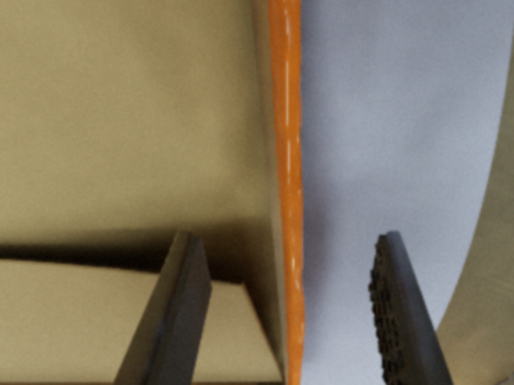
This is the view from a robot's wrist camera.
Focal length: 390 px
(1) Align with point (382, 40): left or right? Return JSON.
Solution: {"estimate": "right"}
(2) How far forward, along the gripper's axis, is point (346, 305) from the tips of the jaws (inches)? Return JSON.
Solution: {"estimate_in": 1.7}
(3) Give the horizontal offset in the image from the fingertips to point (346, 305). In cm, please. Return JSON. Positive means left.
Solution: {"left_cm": -2.7}
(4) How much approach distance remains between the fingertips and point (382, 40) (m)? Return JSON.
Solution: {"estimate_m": 0.041}
